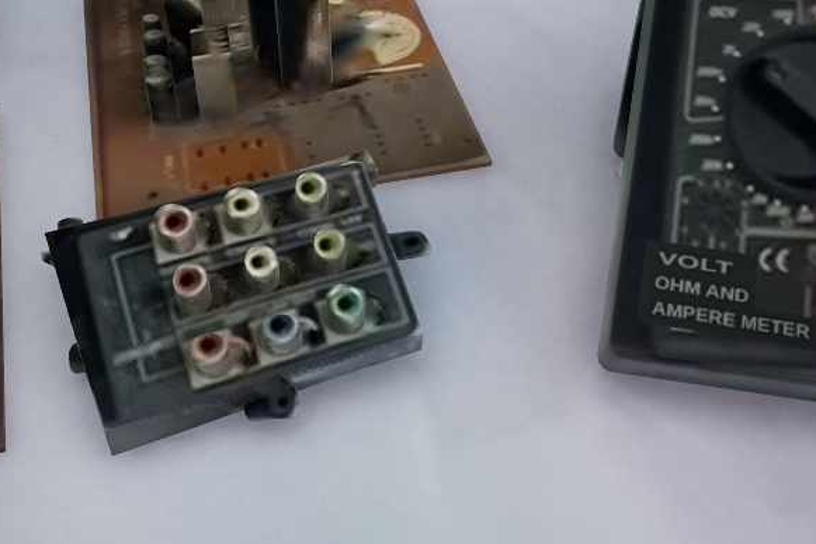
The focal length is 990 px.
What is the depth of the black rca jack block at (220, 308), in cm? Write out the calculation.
Physical span ≈ 7.5 cm
Edges: (77, 341), (400, 268)
Span in pixels = √((400 - 77)² + (341 - 268)²) = 331 px
Distance from the camera = focal length × physical span / span in pixels = 990 × 7.5 / 331 = 22.4 cm
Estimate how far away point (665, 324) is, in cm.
21.8
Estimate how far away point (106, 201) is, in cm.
27.9
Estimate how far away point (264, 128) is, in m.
0.303
